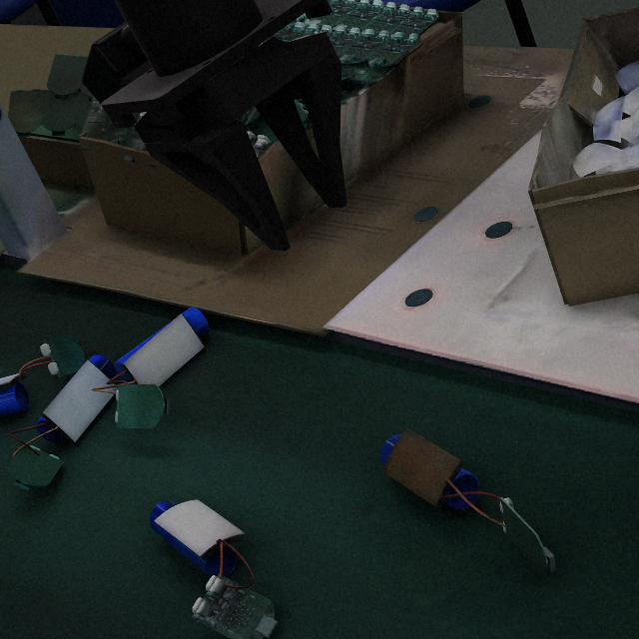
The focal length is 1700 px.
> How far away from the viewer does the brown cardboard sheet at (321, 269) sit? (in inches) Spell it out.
forty-four inches
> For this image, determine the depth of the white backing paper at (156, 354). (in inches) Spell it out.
forty-three inches
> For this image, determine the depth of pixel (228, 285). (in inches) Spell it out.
forty-five inches
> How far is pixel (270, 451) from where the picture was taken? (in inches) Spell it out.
thirty-nine inches
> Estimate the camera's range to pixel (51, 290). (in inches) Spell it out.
fifty inches
